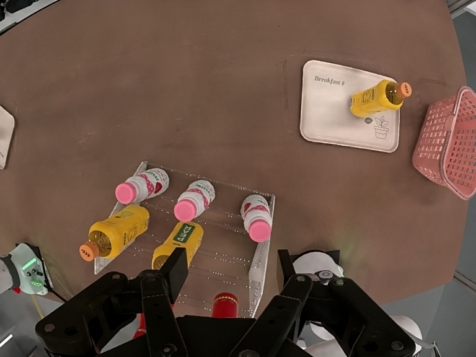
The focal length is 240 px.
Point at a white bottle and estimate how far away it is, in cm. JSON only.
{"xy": [147, 183], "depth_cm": 47.8}
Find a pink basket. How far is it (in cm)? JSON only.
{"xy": [433, 160], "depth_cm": 47.5}
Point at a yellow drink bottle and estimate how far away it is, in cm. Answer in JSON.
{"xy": [363, 105], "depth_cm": 50.1}
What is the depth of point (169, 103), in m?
0.591
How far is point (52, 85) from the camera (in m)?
0.587
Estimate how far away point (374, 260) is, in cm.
63.2
